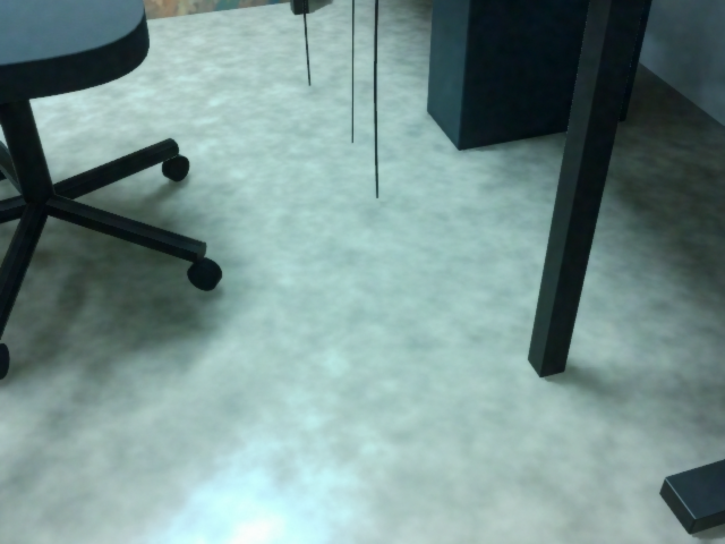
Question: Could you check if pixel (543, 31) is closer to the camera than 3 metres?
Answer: Yes.

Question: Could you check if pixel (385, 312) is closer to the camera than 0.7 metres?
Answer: No.

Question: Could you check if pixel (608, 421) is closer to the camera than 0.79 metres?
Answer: No.

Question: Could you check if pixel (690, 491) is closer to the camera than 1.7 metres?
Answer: Yes.

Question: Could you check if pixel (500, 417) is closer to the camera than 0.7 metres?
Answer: No.

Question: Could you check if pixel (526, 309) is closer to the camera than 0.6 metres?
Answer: No.

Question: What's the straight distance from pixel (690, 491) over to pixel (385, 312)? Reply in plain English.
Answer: The vector from pixel (690, 491) to pixel (385, 312) has a length of 0.56 metres.

